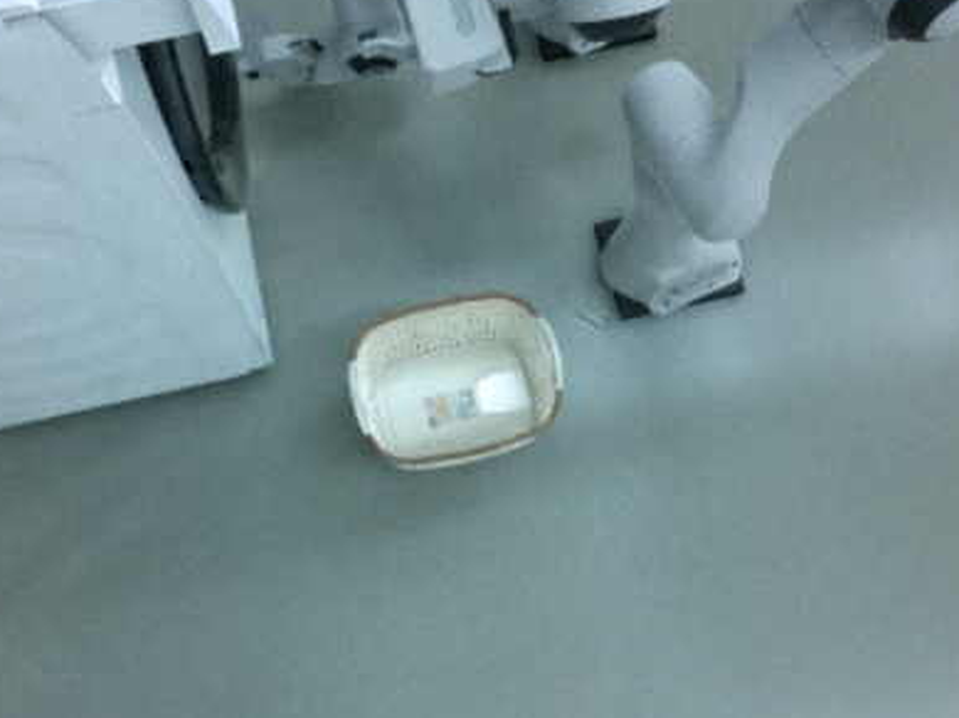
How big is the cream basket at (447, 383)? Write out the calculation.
Actual span ≈ 30.4 cm
Edges: (352, 406), (559, 354)
Apparent span = √((559 - 352)² + (406 - 354)²) = 213 px
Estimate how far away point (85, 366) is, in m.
1.36
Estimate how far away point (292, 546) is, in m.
1.46
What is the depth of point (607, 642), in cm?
141.3
